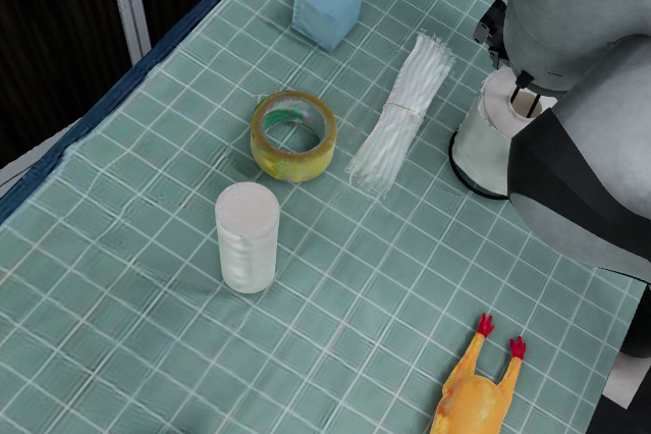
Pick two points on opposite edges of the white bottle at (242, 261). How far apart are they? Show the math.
Actual span ≈ 5.8 cm
Edge pixels: (221, 261), (276, 261)
Apparent span = 276 - 221 = 55 px
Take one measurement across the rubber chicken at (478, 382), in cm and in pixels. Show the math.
Actual span ≈ 7.5 cm
Edge pixels: (450, 374), (513, 392)
Apparent span = √((513 - 450)² + (392 - 374)²) = 66 px
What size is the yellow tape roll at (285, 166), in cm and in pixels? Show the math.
Actual span ≈ 11.5 cm
Edge pixels: (293, 90), (293, 182)
Apparent span = 182 - 90 = 92 px
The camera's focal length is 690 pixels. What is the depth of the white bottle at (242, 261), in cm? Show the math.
Depth = focal length × actual span / apparent span = 690 × 5.8 / 55 = 72.8 cm
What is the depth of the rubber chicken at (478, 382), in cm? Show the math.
Depth = focal length × actual span / apparent span = 690 × 7.5 / 66 = 78.4 cm
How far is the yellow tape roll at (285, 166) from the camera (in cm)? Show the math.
Depth = focal length × actual span / apparent span = 690 × 11.5 / 92 = 86.2 cm
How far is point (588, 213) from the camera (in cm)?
35.0
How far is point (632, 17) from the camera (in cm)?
35.9
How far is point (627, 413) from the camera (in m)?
1.184
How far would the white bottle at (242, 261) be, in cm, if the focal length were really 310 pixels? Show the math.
Depth = focal length × actual span / apparent span = 310 × 5.8 / 55 = 32.7 cm
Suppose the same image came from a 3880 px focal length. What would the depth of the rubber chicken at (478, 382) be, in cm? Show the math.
Depth = focal length × actual span / apparent span = 3880 × 7.5 / 66 = 440.9 cm
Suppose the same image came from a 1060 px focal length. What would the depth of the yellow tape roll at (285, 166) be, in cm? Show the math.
Depth = focal length × actual span / apparent span = 1060 × 11.5 / 92 = 132.5 cm
